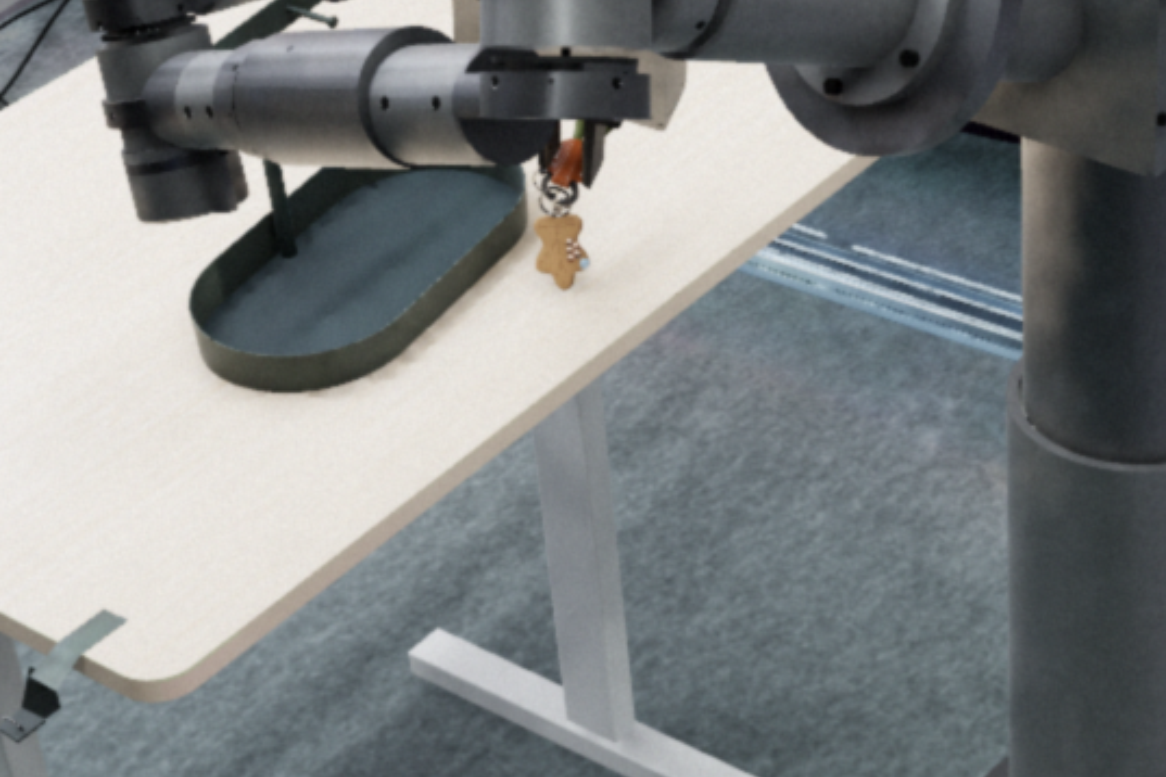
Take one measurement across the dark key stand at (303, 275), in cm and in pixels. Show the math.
True span ~ 19.1 cm
Endpoints: (200, 273), (477, 281)
Apparent span = sqrt((477 - 200)**2 + (281 - 273)**2) = 277 px
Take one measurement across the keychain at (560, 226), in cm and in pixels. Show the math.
True span ~ 9.7 cm
Endpoints: (557, 152), (563, 290)
Apparent span = sqrt((563 - 557)**2 + (290 - 152)**2) = 138 px
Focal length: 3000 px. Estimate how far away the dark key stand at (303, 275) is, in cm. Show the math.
Distance = focal length * true span / apparent span = 3000 * 19.1 / 277 = 206.9 cm
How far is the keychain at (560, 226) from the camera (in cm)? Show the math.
Distance = focal length * true span / apparent span = 3000 * 9.7 / 138 = 210.9 cm
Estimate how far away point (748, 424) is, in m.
3.23
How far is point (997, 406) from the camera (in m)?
3.24
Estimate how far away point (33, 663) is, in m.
2.94
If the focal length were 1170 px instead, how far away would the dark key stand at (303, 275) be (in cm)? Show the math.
Distance = focal length * true span / apparent span = 1170 * 19.1 / 277 = 80.7 cm
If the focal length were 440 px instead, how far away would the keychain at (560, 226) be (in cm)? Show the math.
Distance = focal length * true span / apparent span = 440 * 9.7 / 138 = 30.9 cm
